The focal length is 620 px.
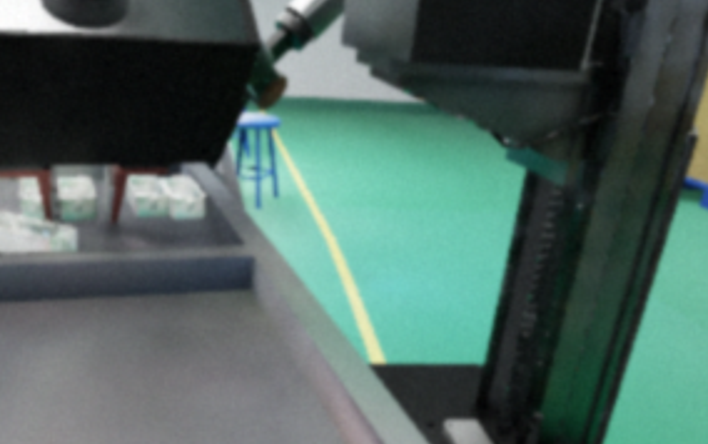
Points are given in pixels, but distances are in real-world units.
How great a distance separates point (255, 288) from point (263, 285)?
1.4 cm

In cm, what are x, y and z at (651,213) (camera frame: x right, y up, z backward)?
(33.9, 0.7, -79.6)

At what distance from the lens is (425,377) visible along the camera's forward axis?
1.125 metres

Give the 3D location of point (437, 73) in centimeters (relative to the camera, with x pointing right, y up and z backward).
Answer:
(7.5, 14.3, -63.7)

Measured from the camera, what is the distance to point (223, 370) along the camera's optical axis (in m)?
0.233

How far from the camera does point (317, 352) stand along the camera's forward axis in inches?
8.78

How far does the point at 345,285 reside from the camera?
2255 mm

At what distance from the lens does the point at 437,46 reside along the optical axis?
560 millimetres

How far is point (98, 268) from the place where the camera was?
0.894 ft

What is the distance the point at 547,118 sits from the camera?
695 millimetres

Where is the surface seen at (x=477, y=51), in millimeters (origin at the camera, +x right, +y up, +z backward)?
(100, 146, -570)

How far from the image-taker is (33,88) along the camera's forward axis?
0.790 feet

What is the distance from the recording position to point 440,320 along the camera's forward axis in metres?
2.078
